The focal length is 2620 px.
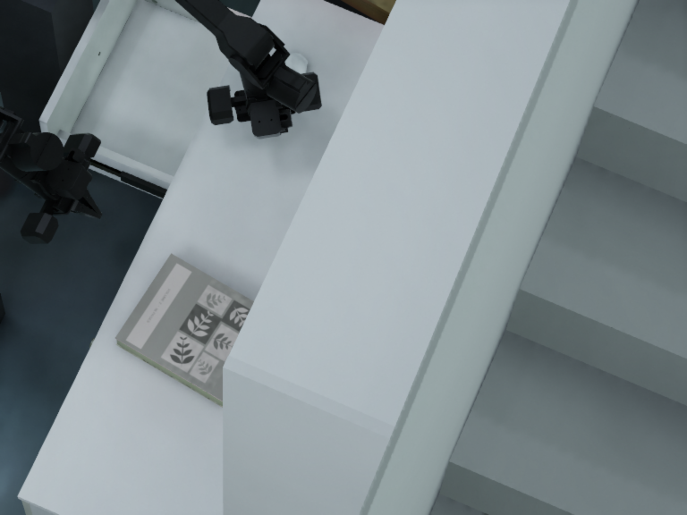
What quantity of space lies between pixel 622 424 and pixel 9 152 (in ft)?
3.426

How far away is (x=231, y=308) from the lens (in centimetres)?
428.2

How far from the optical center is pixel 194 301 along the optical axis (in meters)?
4.283

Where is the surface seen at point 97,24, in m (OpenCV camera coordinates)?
(-0.423, -0.402, 4.509)

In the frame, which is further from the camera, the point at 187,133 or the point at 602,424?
the point at 187,133

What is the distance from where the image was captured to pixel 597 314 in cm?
334.9

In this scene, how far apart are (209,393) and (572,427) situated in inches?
36.22

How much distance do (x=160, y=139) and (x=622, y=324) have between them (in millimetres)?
1486

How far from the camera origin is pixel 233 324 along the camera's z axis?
4.273 metres

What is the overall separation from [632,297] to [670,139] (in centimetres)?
22.7

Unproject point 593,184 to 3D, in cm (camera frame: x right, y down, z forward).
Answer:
(32.6, -9.5, 340.9)

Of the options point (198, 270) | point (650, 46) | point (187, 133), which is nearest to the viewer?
point (650, 46)

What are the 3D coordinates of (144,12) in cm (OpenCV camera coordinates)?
(-35.9, -44.3, 471.7)

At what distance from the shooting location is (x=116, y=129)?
463.7cm

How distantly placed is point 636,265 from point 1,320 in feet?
6.594

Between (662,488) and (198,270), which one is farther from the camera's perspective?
(198,270)

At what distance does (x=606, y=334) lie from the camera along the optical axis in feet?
11.074

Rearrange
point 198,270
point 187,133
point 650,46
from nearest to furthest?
1. point 650,46
2. point 198,270
3. point 187,133

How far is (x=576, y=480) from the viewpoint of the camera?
3450mm

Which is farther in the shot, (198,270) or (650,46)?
(198,270)

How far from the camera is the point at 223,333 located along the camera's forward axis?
13.999ft

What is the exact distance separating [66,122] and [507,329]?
4.330 feet

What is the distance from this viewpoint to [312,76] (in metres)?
4.338
